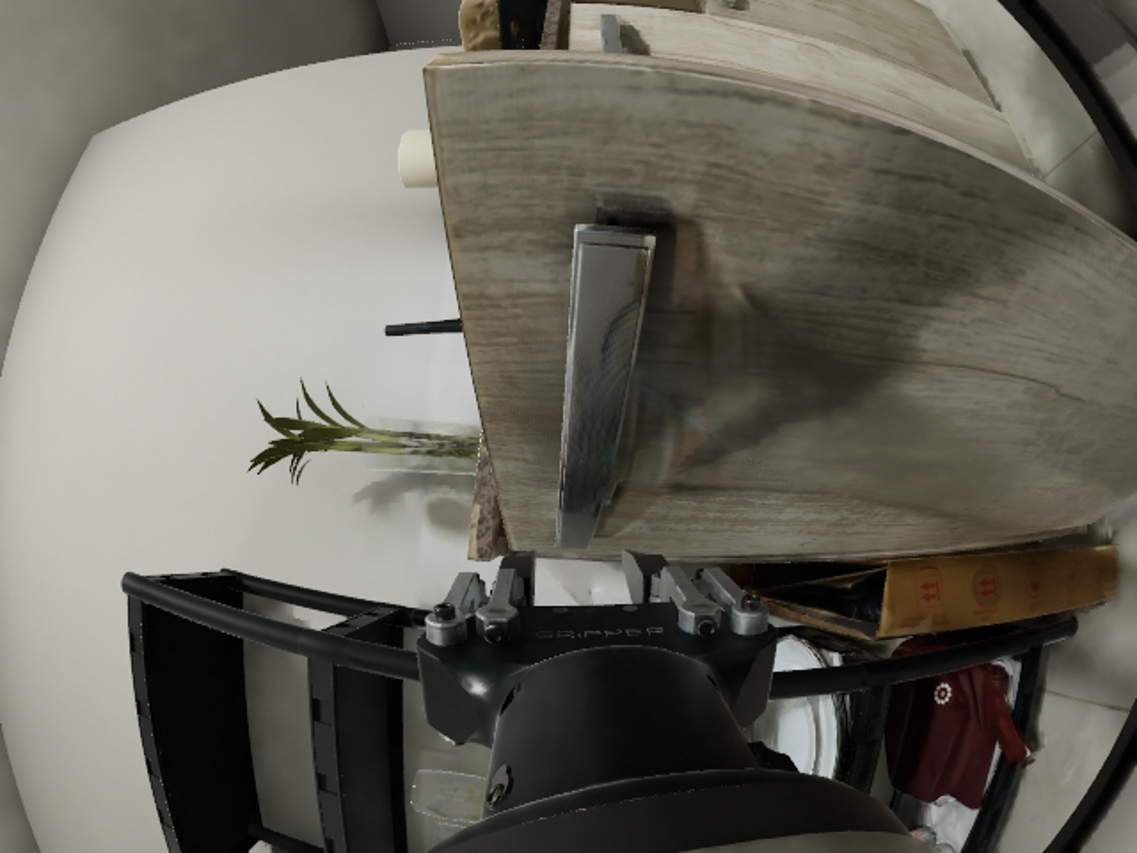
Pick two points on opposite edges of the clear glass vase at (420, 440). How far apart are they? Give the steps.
Real size: about 7.0 cm
Edge pixels: (418, 470), (423, 419)
Size in pixels = sqrt((423 - 418)^2 + (470 - 419)^2) = 51 px
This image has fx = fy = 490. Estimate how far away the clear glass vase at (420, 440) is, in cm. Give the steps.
Distance = focal length * real size / size in pixels = 490 * 7.0 / 51 = 67.3 cm
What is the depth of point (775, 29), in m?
0.469
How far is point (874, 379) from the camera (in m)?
0.185
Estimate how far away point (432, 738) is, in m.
0.699
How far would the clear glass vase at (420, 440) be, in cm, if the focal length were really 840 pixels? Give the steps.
Distance = focal length * real size / size in pixels = 840 * 7.0 / 51 = 115.3 cm
